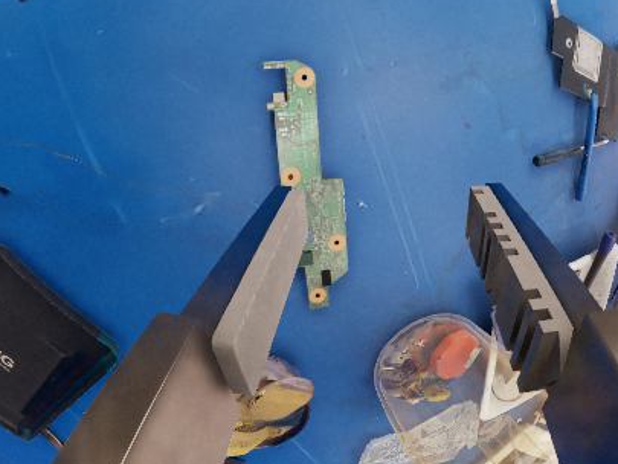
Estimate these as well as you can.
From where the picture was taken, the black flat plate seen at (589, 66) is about 16.2cm away.
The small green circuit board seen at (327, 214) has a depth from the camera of 16.4cm.
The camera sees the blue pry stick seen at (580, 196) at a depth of 19.4cm.
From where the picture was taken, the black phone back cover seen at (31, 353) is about 16.3cm away.
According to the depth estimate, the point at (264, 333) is 5.2cm from the camera.
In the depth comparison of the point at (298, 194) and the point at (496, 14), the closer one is the point at (298, 194).
